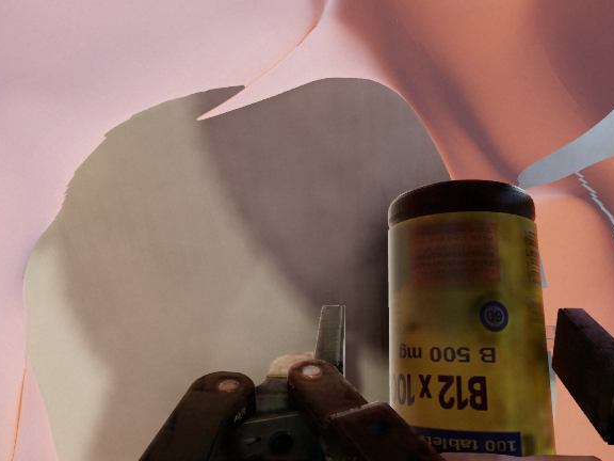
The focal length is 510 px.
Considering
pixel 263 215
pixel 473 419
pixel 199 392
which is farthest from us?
pixel 263 215

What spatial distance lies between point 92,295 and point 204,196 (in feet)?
0.163

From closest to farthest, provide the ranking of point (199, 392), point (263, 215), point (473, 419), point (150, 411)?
point (199, 392) → point (473, 419) → point (150, 411) → point (263, 215)

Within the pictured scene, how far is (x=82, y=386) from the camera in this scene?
16.5cm

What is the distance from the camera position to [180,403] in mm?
105

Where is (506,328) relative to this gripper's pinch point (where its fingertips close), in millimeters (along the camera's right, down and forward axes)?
(10, -5, -27)

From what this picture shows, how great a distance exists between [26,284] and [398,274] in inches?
4.73

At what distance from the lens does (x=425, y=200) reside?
15.3 centimetres

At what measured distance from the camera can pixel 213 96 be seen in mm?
196

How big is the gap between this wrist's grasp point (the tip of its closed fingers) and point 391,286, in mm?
23

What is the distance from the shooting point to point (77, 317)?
0.170 m

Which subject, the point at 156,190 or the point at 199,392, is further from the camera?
the point at 156,190

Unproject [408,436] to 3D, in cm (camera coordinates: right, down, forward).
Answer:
(1.8, 3.6, 8.7)

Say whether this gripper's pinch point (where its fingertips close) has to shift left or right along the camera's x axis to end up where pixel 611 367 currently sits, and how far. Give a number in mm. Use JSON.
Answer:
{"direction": "right", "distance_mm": 29}

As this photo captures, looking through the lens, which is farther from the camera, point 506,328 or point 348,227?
point 348,227

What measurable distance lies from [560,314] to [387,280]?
6.0cm

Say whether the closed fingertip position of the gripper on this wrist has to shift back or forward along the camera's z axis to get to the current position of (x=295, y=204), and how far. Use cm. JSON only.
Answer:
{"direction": "forward", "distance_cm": 2.5}

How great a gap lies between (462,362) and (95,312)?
11.7cm

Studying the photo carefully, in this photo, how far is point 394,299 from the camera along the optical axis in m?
0.158

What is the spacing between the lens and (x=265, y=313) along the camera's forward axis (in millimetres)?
179

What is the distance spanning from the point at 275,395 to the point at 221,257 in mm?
74

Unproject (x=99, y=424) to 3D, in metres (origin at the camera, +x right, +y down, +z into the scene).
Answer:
(-0.065, 0.061, 0.163)

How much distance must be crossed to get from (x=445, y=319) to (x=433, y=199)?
0.118ft

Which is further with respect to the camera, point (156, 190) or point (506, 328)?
point (156, 190)

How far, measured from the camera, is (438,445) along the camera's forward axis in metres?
0.135

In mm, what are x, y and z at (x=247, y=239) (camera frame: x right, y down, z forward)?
(-21, 3, 185)

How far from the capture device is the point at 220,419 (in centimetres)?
10.0
